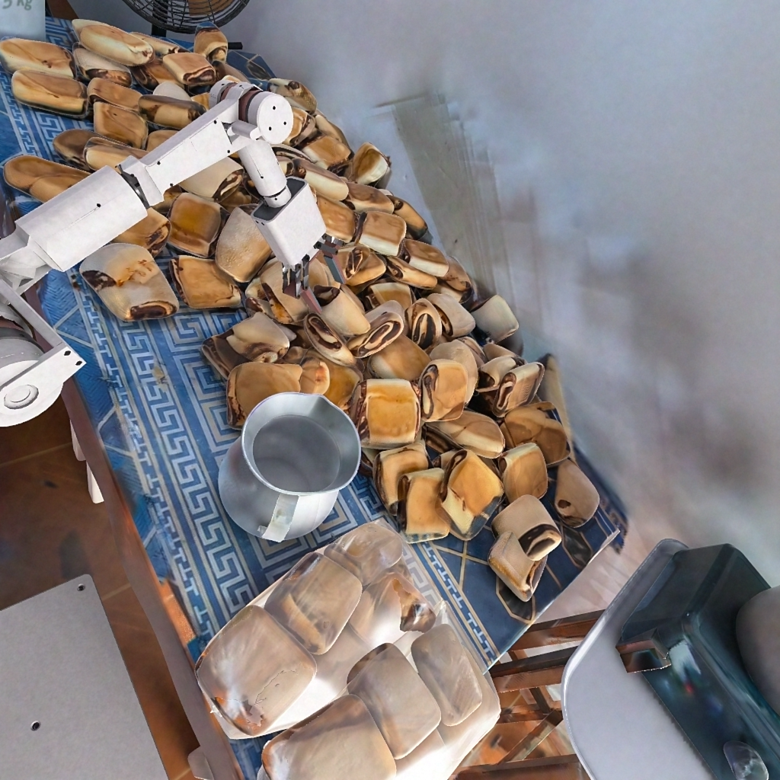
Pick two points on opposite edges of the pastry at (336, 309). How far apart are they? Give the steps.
Actual size ≈ 11.5 cm
Endpoints: (313, 286), (361, 334)
Size in pixels = √((361 - 313)² + (334 - 286)²) = 68 px
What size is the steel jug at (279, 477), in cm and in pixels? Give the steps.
Actual size ≈ 20.2 cm
Endpoints: (244, 529), (331, 402)
Size in pixels = √((331 - 244)² + (529 - 402)²) = 154 px
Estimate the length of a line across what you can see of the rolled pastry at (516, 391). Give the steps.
Actual size ≈ 10.5 cm
Endpoints: (507, 412), (529, 363)
Size in pixels = √((529 - 507)² + (412 - 363)²) = 54 px
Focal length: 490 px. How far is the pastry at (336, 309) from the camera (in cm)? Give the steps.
Depth = focal length · actual size / size in pixels = 490 · 11.5 / 68 = 82.9 cm
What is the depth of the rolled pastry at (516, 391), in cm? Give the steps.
Depth = focal length · actual size / size in pixels = 490 · 10.5 / 54 = 95.3 cm
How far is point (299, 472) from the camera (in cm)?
77.3
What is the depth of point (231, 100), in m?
0.501
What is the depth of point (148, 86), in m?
1.118
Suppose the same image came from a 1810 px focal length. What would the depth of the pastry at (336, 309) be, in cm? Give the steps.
Depth = focal length · actual size / size in pixels = 1810 · 11.5 / 68 = 306.1 cm
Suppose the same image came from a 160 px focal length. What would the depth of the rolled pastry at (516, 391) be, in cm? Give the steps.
Depth = focal length · actual size / size in pixels = 160 · 10.5 / 54 = 31.1 cm
